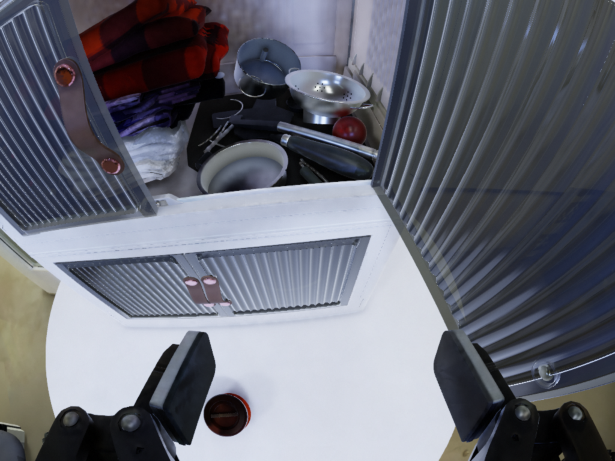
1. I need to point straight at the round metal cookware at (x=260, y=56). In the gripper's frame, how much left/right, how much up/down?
Left 72 millimetres / up 187 millimetres.
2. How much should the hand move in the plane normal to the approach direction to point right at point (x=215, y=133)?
Left 122 millimetres / up 77 millimetres.
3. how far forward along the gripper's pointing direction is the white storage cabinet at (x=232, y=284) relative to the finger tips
224 millimetres.
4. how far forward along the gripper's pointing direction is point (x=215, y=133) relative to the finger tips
266 millimetres.
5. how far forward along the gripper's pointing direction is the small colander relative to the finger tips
210 millimetres.
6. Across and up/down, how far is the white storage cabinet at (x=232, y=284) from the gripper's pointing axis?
Left 104 millimetres / down 111 millimetres.
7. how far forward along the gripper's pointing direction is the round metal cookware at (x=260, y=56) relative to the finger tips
319 millimetres.
